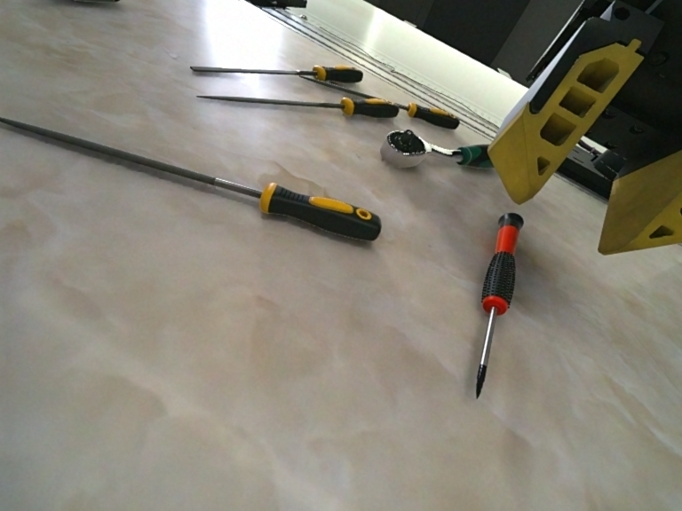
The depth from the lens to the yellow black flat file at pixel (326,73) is 26 centimetres.
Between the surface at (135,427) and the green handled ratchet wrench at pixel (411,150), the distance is 21 centimetres.
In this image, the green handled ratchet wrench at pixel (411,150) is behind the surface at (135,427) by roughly 13 centimetres.
